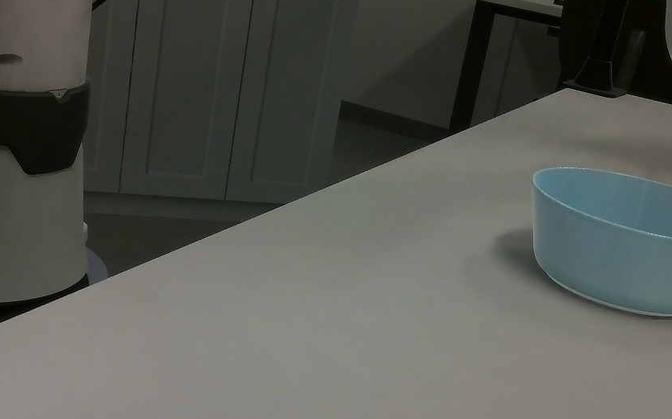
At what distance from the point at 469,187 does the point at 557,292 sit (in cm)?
17.8

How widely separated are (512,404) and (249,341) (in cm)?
10.8

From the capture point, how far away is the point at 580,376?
15.99 inches

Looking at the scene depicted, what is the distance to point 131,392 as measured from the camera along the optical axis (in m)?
0.331

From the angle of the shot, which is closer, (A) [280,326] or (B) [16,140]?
(A) [280,326]

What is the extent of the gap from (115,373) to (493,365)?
6.28 inches

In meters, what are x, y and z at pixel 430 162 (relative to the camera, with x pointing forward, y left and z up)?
(0.716, -0.071, 0.036)

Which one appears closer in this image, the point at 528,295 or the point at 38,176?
the point at 528,295

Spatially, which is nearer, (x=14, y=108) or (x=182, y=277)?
(x=182, y=277)

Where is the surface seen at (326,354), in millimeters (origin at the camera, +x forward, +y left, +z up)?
(385, 4, -59)

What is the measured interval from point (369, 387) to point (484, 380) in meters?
0.053

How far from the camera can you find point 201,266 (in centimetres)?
44.9

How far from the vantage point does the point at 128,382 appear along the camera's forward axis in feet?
1.105

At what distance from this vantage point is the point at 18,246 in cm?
62.1

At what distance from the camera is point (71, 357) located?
0.347 metres

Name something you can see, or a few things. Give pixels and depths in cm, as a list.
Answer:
- blue bowl [632,223]: 56.8 cm

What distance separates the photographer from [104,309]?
0.388 m

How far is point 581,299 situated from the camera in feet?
1.626
